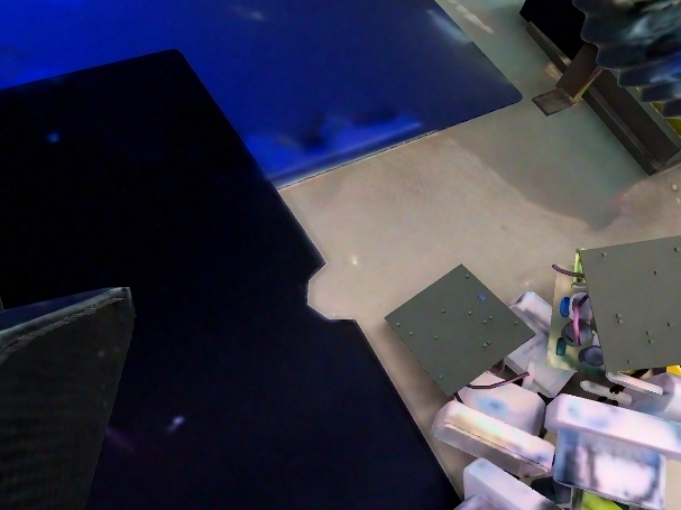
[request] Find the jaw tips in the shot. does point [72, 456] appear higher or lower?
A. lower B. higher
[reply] A
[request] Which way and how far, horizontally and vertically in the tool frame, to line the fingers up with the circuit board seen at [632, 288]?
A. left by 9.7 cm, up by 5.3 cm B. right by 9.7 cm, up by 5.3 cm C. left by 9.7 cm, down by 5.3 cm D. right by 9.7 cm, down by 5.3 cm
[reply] D
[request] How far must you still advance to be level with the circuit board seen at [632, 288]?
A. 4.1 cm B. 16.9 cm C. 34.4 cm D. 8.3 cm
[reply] D
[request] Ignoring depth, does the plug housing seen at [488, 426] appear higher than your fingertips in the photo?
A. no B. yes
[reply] A
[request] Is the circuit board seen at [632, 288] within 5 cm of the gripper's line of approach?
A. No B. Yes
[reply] A
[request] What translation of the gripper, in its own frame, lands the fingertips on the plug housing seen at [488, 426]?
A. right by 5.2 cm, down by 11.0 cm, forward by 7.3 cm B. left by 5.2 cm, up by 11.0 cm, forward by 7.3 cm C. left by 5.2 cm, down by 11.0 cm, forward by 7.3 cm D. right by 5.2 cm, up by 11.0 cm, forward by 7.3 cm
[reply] A
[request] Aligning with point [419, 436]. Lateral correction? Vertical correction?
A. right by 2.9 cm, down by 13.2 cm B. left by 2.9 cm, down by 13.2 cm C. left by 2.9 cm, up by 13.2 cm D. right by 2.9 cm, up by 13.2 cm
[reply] A
